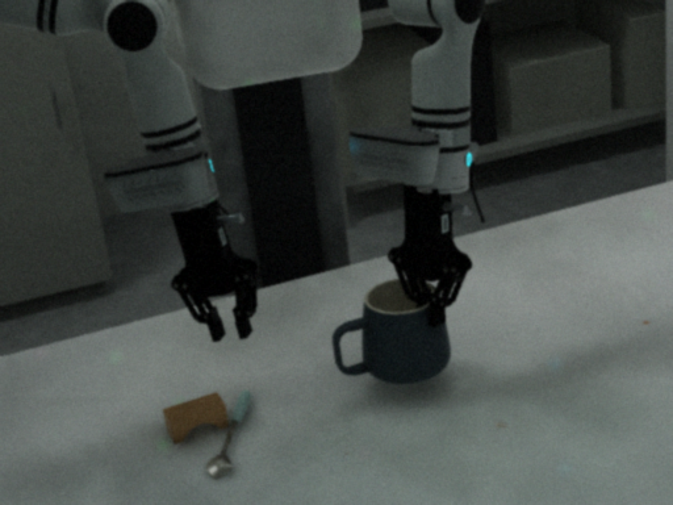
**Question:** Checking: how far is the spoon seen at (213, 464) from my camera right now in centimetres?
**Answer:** Approximately 135 cm

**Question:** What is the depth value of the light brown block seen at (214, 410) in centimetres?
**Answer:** Approximately 141 cm

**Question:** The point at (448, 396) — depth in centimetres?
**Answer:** Approximately 143 cm

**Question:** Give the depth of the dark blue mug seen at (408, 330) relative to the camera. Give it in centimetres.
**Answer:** Approximately 138 cm

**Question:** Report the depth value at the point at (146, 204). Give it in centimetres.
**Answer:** Approximately 128 cm

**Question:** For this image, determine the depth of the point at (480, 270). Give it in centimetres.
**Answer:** Approximately 166 cm

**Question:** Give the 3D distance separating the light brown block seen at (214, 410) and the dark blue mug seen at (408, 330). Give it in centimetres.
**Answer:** Approximately 21 cm

